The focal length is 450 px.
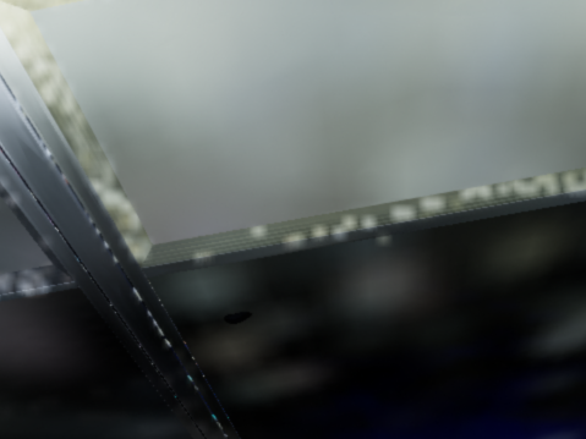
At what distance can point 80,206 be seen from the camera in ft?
1.36

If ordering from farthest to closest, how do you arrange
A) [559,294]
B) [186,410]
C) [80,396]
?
[186,410]
[80,396]
[559,294]

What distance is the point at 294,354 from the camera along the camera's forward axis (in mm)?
609

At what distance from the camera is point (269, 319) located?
554mm

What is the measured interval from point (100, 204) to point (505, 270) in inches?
17.69

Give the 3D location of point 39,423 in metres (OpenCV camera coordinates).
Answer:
(-0.381, 0.308, 0.674)

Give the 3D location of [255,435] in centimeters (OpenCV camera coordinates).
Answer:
(-6.5, 37.0, 76.6)

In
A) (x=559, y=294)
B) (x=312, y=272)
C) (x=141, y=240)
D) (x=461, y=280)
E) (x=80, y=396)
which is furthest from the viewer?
(x=80, y=396)

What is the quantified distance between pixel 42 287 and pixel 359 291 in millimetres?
351

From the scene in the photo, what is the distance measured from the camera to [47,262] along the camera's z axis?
0.47 meters

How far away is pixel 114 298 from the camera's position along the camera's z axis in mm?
502

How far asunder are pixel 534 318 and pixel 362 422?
0.34m

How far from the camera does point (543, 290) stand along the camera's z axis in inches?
22.15

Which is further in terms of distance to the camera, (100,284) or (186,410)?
(186,410)

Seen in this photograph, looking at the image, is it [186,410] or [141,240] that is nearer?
[141,240]

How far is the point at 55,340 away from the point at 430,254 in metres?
0.46

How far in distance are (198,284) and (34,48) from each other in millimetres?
274

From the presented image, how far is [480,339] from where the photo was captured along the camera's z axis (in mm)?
625

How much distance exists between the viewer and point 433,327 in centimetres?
59.5

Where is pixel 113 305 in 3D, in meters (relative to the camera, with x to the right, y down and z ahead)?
(-0.204, 0.097, 0.509)

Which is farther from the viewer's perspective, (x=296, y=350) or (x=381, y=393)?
(x=381, y=393)

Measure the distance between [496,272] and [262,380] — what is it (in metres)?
0.35

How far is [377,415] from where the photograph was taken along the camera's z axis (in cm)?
75.3
